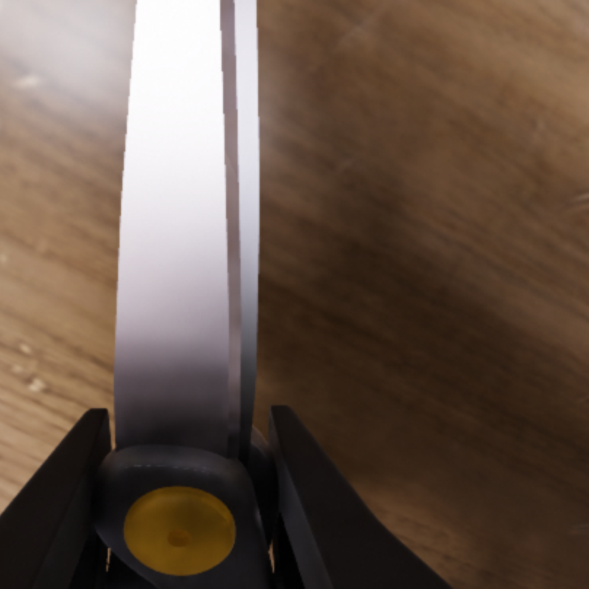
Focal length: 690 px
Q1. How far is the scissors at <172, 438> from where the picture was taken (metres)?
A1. about 0.089 m

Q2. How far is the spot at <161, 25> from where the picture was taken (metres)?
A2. about 0.064 m

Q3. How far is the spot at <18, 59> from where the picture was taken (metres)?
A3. about 0.129 m

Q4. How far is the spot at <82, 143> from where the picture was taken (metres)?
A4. about 0.139 m

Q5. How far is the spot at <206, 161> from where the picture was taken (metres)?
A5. about 0.071 m

